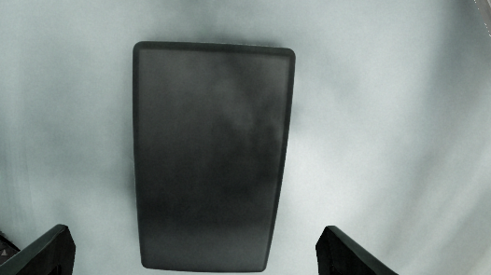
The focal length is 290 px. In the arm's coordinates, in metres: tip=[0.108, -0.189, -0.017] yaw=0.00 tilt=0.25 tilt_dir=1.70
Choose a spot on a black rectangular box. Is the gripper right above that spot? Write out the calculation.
Black rectangular box: pixel (182, 151)
Where the gripper would land: (197, 202)
Offset right in the picture ≈ -0.007 m
Offset up in the picture ≈ 0.024 m
Picture right, in the arm's axes = (cos(yaw), sin(yaw)) = (cos(0.00), sin(0.00)) = (1.000, 0.000)
Picture up, in the arm's axes = (-sin(yaw), cos(yaw)) = (0.000, 1.000)
Move = offset right × picture right + offset up × picture up = -0.007 × (1.000, 0.000) + 0.024 × (0.000, 1.000) = (-0.007, 0.024) m
New position = tip + move = (0.108, -0.189) + (-0.007, 0.024) = (0.101, -0.165) m
Length of the move = √((-0.007)² + 0.024²) = 0.025 m
Lined up (within 0.02 m)? 0.025 ≥ 0.02, so no
